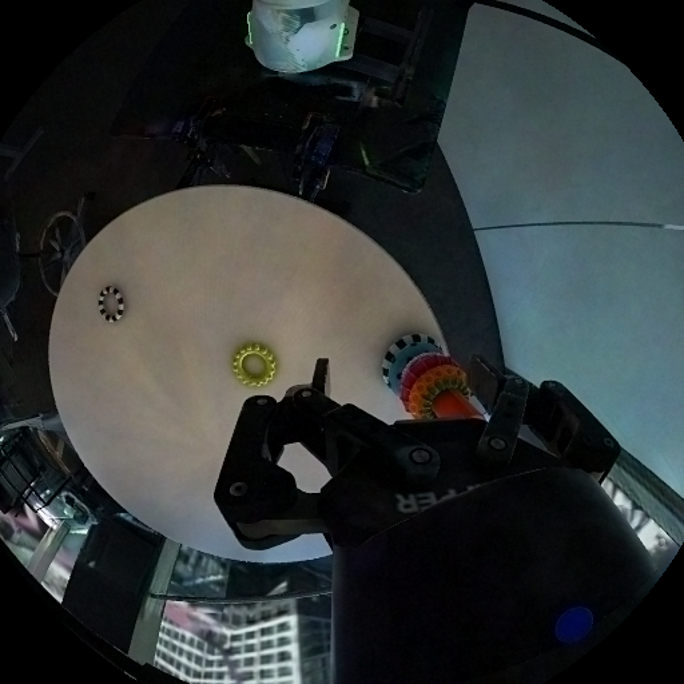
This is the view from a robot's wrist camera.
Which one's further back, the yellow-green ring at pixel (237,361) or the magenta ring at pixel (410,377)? yellow-green ring
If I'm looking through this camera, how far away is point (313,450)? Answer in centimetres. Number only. 11.1
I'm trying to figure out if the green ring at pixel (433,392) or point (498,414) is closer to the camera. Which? point (498,414)
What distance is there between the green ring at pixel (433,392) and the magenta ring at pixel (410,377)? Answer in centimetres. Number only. 3.9
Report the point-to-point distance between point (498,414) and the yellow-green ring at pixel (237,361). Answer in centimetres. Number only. 37.7
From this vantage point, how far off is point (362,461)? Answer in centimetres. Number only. 7.9
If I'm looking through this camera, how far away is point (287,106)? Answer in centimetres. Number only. 32.2
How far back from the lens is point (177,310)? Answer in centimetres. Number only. 36.8
